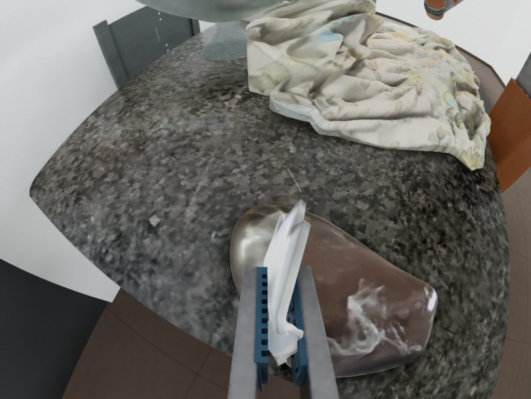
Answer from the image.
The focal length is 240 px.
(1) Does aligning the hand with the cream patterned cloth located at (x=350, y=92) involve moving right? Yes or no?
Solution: yes
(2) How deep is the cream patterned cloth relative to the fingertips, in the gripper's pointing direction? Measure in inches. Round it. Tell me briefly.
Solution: Around 12 inches to go.
